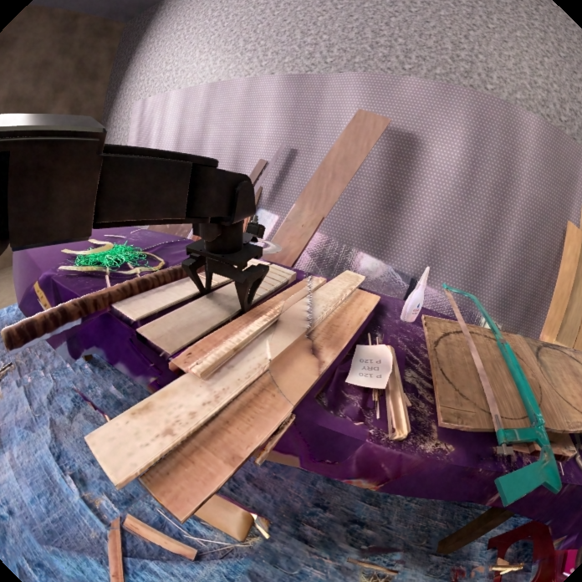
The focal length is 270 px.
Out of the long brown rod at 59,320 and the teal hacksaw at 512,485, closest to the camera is the teal hacksaw.
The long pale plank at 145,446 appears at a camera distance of 17.3 centimeters.
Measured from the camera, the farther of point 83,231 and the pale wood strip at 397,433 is the pale wood strip at 397,433.
